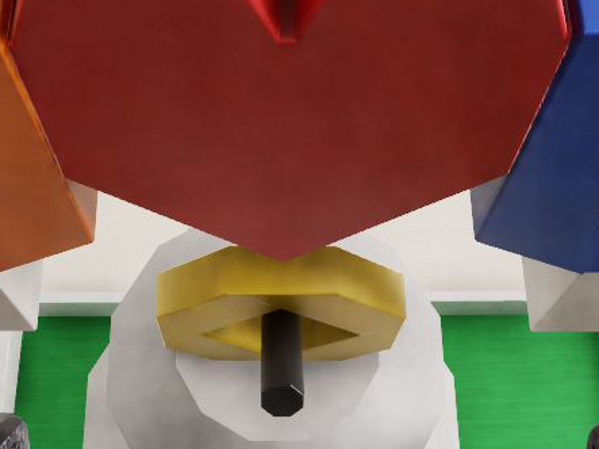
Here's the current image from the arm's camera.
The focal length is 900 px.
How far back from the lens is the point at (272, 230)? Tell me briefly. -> That's 7.5 centimetres.
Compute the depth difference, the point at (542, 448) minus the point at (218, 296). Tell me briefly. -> The point at (542, 448) sits 22.5 centimetres further back.
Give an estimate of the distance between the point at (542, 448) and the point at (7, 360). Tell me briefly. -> Looks like 19.4 centimetres.
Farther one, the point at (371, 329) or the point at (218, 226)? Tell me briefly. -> The point at (371, 329) is farther.
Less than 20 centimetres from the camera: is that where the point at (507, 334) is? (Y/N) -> N
